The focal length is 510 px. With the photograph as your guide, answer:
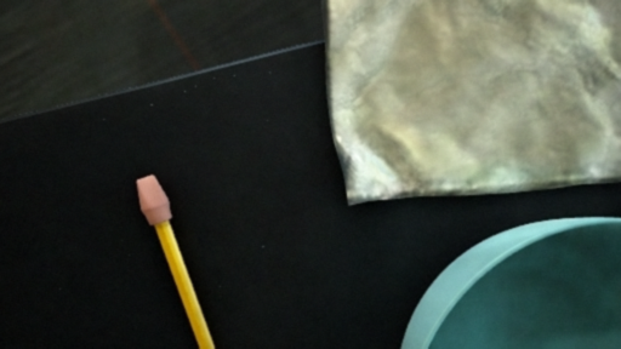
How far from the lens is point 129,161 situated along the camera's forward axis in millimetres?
253

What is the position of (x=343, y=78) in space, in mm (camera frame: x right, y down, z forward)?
(17, -49, 255)

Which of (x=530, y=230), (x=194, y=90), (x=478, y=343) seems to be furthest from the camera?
(x=478, y=343)

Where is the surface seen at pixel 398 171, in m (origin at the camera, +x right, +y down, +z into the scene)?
(0.046, -0.002, 0.263)

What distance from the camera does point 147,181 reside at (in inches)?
9.70

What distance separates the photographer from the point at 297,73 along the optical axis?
257 millimetres

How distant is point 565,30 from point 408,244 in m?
0.140

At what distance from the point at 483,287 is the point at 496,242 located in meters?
0.063

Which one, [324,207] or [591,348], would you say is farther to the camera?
[591,348]

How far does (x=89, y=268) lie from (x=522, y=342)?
23.6 cm

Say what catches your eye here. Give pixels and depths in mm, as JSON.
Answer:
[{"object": "yellow pencil", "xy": [159, 218], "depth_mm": 245}]

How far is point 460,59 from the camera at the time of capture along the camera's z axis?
26.0cm

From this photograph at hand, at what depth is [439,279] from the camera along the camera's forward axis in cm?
23.7

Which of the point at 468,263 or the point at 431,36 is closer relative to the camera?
the point at 468,263

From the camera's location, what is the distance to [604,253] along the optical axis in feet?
0.871

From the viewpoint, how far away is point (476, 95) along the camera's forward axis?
0.264 m

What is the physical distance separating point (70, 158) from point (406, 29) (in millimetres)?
180

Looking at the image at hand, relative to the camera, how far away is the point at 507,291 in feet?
0.912
